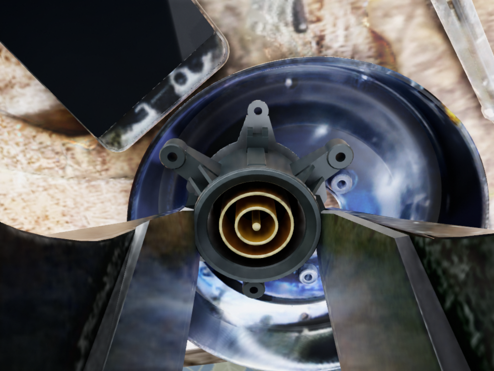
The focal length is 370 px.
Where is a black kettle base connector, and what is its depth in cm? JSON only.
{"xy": [267, 217], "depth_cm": 11.8}
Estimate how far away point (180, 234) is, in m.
0.081
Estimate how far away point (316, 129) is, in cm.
16.0
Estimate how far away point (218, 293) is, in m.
0.200
